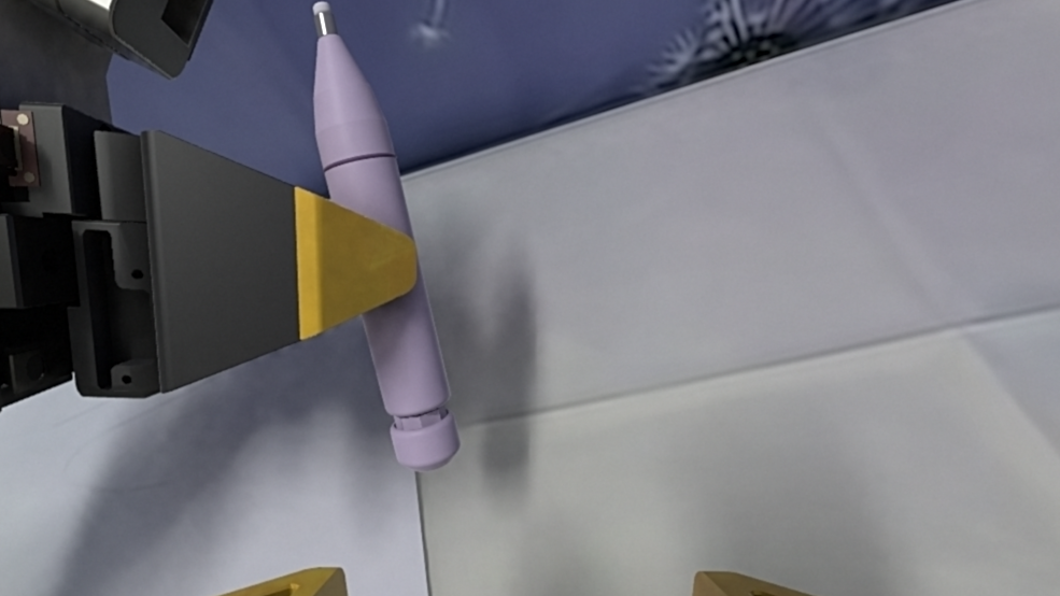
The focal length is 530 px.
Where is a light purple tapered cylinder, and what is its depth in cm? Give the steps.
Position in the image: (347, 112)
Edge pixels: (316, 135), (386, 120)
Size in the image = sqrt((386 - 316)^2 + (135 - 120)^2) = 72 px
Real size: about 2.0 cm
Depth = focal length * real size / size in the image = 530 * 2.0 / 72 = 14.7 cm
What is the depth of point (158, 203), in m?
0.118
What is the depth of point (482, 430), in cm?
24.6
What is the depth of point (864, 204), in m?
0.248
